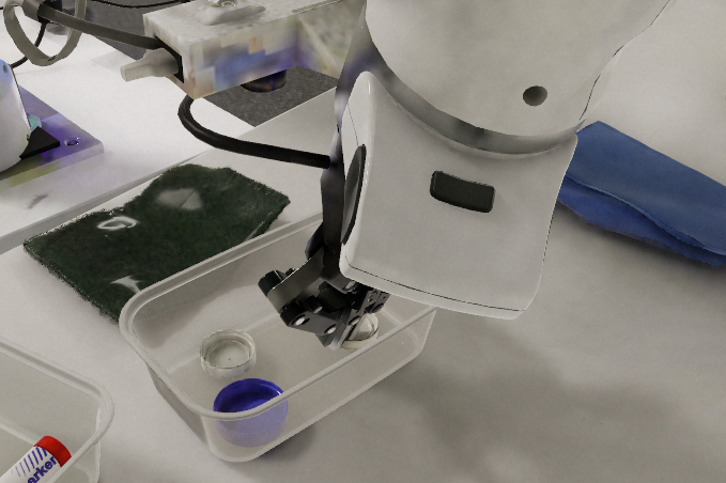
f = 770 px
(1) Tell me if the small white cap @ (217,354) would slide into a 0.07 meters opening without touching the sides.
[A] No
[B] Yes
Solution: [B] Yes
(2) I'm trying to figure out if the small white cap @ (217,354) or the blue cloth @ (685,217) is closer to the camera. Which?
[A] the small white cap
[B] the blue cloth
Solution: [A] the small white cap
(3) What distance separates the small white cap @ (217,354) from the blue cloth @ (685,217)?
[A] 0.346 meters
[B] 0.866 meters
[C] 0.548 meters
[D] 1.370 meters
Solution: [A] 0.346 meters
